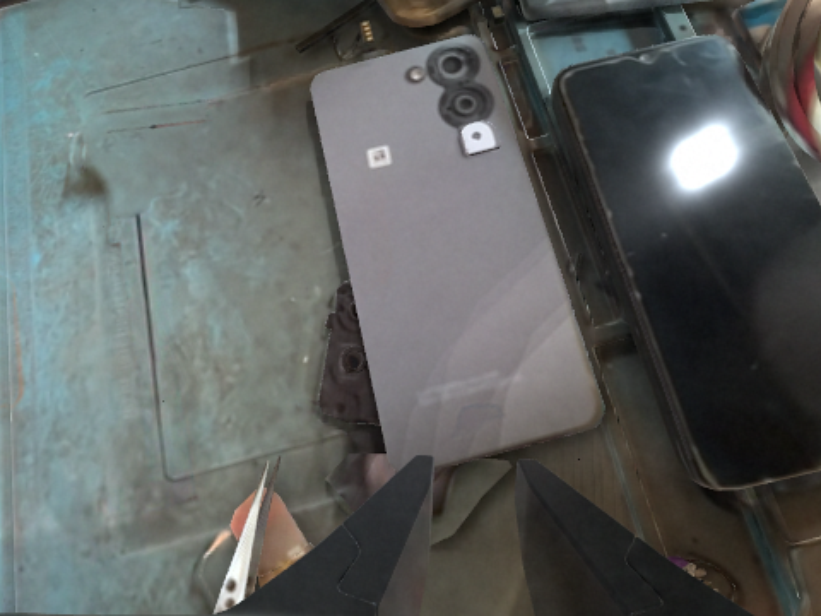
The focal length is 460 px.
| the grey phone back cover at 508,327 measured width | 72 mm |
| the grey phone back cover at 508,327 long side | 158 mm |
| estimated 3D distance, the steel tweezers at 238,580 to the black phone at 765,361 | 173 mm |
